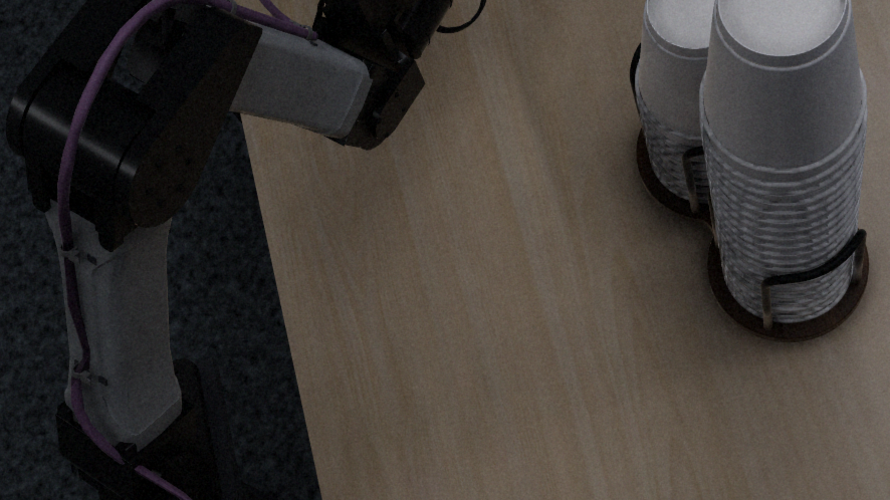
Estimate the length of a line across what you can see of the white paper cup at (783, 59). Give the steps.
True size ≈ 7.3 cm
Opposite edges: (707, 59), (858, 59)
Apparent size = 858 - 707 = 151 px
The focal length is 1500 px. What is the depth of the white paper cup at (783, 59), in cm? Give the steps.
Distance = focal length * true size / apparent size = 1500 * 7.3 / 151 = 72.5 cm
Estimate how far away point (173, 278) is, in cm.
200.1
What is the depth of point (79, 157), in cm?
79.4
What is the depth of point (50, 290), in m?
2.043
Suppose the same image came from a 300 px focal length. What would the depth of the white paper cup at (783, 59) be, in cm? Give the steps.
Distance = focal length * true size / apparent size = 300 * 7.3 / 151 = 14.5 cm
